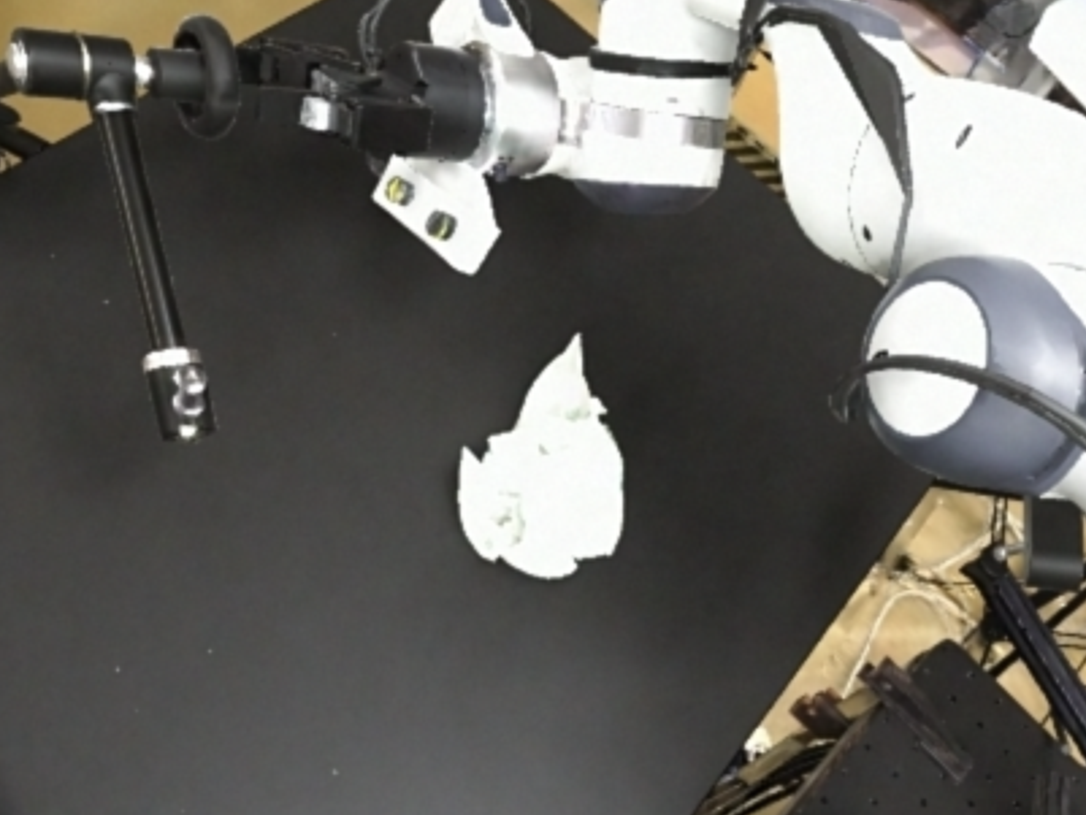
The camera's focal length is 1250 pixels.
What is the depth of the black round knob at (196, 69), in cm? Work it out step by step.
Physical span ≈ 5.2 cm
Endpoints: (173, 46), (238, 110)
Span in pixels = √((238 − 173)² + (110 − 46)²) = 91 px
Distance from the camera = focal length × physical span / span in pixels = 1250 × 5.2 / 91 = 71.4 cm
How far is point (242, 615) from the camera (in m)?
0.840
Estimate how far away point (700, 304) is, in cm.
111.2
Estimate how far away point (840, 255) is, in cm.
69.8
